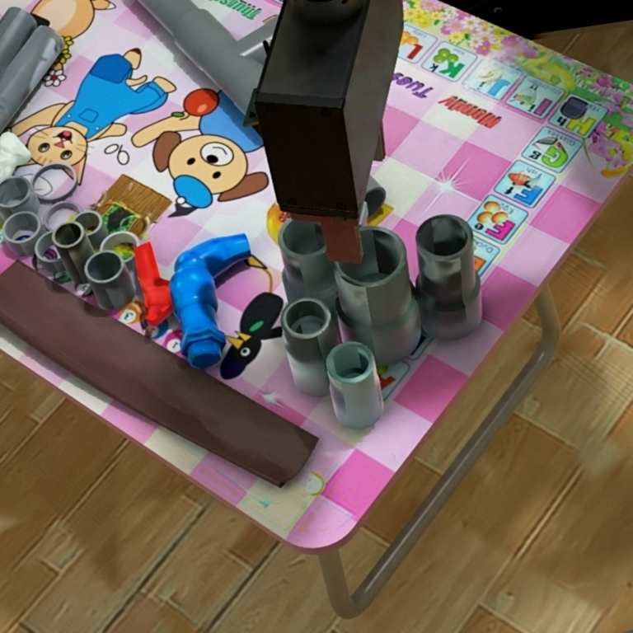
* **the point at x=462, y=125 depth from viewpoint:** 1016 mm.
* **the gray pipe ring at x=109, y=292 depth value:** 944 mm.
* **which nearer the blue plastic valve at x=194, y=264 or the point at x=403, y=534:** The blue plastic valve at x=194, y=264.
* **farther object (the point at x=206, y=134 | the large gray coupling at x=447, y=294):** The point at x=206, y=134.
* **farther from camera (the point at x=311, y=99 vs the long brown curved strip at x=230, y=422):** The long brown curved strip at x=230, y=422.
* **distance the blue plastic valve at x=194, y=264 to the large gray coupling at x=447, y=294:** 185 mm.
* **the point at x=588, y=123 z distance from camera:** 1003 mm.
